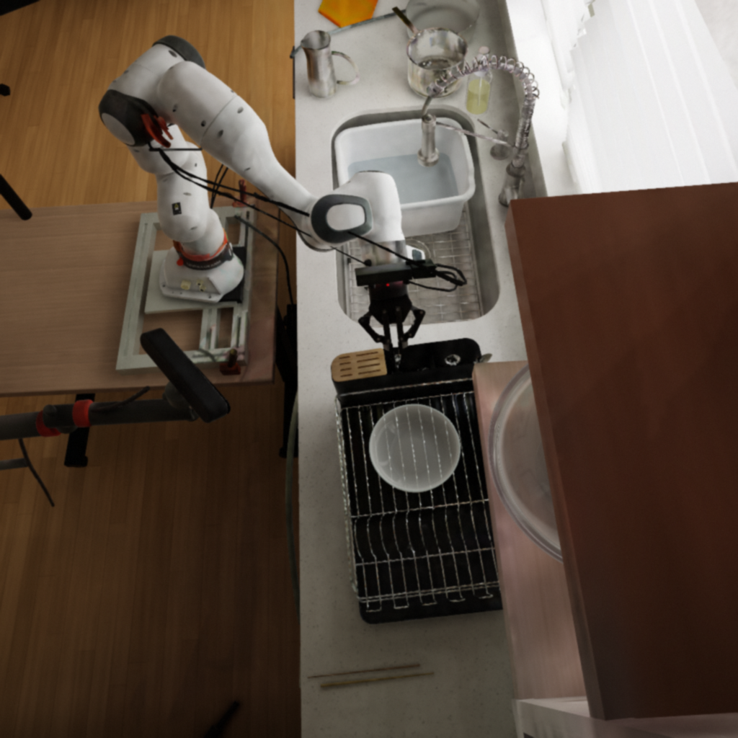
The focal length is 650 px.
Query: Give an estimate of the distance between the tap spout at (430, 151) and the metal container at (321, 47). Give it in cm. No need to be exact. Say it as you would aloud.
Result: Fifty-six centimetres
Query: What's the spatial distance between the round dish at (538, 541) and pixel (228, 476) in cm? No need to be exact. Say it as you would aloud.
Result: One hundred seventy-eight centimetres
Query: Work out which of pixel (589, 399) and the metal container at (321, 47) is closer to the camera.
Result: Pixel (589, 399)
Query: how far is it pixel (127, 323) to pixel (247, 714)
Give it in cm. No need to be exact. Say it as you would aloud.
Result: One hundred twenty-six centimetres
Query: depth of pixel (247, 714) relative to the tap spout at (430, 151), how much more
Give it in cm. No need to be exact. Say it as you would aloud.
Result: Fifty-one centimetres
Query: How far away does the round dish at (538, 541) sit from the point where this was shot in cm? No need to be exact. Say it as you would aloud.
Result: Seventy-three centimetres
